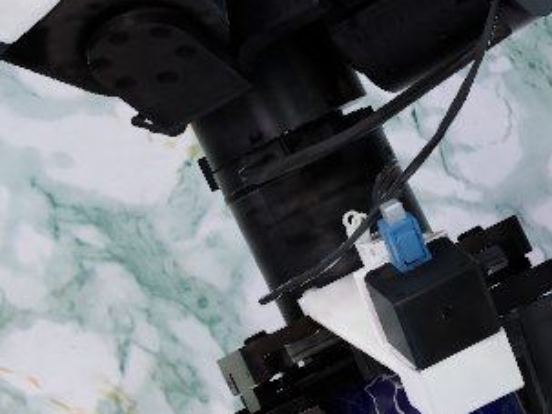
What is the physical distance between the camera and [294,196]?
5.270 feet

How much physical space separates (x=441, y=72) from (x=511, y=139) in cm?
25.8

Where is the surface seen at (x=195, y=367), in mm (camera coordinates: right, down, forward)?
(-29, 58, 1804)

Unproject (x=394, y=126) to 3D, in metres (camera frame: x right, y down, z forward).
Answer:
(0.044, -0.030, 1.855)

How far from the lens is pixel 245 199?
5.303 ft

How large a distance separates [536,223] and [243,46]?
26.7 centimetres

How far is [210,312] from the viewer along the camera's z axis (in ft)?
5.961

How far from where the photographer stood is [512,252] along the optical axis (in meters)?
1.608

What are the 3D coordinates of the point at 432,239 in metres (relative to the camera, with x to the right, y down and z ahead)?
(0.049, 0.010, 1.548)

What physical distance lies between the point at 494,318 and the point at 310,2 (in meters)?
0.123

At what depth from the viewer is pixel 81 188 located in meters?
1.858

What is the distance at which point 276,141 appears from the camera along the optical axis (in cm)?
160.6

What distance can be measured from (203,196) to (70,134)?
2.41 inches

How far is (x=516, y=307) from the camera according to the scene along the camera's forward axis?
63.17 inches

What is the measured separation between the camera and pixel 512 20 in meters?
1.587

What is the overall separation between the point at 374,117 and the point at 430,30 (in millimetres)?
34

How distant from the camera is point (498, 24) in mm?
1587
